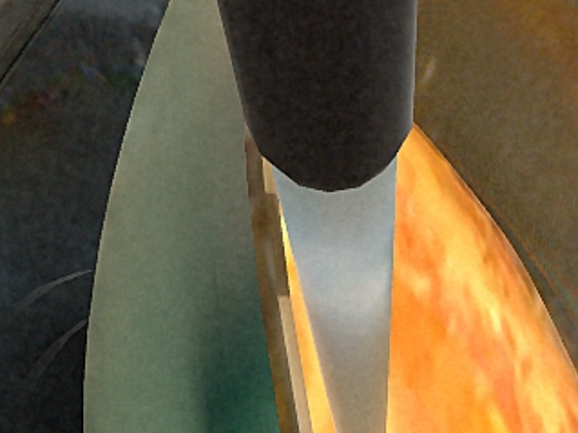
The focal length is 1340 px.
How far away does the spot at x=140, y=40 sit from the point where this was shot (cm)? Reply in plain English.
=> The camera sees the spot at x=140, y=40 at a depth of 55.4 centimetres.
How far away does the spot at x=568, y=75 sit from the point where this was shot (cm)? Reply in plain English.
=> The camera sees the spot at x=568, y=75 at a depth of 57.3 centimetres.
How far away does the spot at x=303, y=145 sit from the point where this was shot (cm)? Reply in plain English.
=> The camera sees the spot at x=303, y=145 at a depth of 16.0 centimetres.
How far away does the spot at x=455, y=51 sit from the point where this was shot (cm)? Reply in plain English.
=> The camera sees the spot at x=455, y=51 at a depth of 53.6 centimetres.
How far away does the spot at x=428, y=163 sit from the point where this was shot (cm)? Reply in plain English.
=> The camera sees the spot at x=428, y=163 at a depth of 53.4 centimetres.
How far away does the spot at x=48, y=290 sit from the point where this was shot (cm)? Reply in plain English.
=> The camera sees the spot at x=48, y=290 at a depth of 43.0 centimetres.
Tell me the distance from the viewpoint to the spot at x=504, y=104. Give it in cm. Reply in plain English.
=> In this image, the depth of the spot at x=504, y=104 is roughly 56.3 centimetres.
